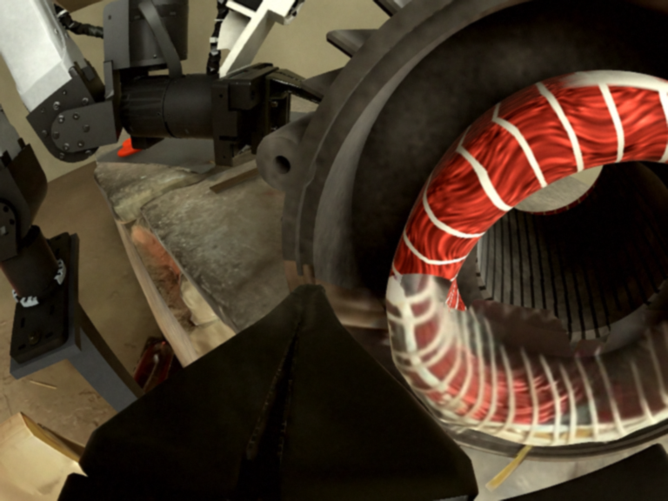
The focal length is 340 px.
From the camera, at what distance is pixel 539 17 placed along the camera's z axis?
0.075 m

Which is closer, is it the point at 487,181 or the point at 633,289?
the point at 487,181

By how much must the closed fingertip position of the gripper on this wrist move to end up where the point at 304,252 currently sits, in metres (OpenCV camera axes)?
(-0.003, -0.015, 0.016)

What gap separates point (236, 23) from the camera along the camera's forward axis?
208 mm

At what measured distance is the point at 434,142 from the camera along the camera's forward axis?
0.115 m

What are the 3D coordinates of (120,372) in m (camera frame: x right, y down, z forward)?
(-0.303, 0.173, 0.400)

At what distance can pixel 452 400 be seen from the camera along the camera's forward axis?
132mm

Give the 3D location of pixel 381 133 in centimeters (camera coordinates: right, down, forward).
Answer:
(1.7, -4.3, 12.0)

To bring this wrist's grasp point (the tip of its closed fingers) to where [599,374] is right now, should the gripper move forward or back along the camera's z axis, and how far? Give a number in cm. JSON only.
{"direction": "forward", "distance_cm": 2.4}

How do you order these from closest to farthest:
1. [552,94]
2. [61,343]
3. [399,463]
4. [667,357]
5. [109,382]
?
[399,463]
[552,94]
[667,357]
[61,343]
[109,382]

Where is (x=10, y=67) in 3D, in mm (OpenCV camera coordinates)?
(-250, -141, 151)

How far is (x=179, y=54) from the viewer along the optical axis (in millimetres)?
226

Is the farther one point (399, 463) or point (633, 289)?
point (633, 289)

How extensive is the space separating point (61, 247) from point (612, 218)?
53.9cm

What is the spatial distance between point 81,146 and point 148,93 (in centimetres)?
6.9

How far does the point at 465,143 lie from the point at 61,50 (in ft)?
0.931

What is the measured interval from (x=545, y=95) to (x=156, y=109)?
0.265 meters

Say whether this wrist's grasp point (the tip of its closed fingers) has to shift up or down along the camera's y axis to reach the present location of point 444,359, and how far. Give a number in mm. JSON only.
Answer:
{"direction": "down", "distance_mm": 27}

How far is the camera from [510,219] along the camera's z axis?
0.708 ft

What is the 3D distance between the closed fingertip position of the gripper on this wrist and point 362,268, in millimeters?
65

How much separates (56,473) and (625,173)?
25.03 inches

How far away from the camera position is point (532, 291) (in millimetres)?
163

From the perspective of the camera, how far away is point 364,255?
0.157m

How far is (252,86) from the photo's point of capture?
7.98 inches

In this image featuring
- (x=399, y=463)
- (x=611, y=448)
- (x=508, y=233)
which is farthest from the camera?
(x=508, y=233)

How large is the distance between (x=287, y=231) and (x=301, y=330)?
5.3cm

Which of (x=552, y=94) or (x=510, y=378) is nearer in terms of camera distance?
(x=552, y=94)
